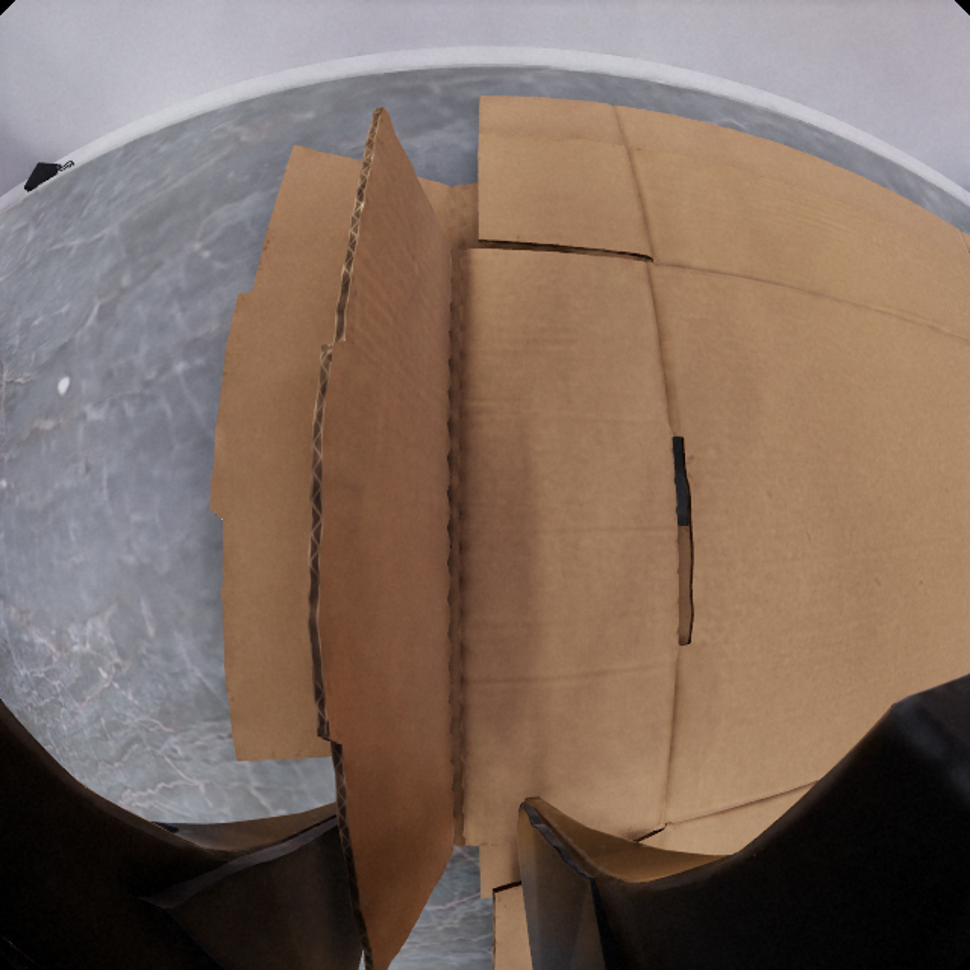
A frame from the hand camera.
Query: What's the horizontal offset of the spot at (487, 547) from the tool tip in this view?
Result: Right by 8 millimetres
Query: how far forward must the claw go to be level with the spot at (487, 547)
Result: Around 34 millimetres
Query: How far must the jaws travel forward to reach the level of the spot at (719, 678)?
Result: Around 22 millimetres
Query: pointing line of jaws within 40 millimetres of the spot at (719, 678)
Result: No
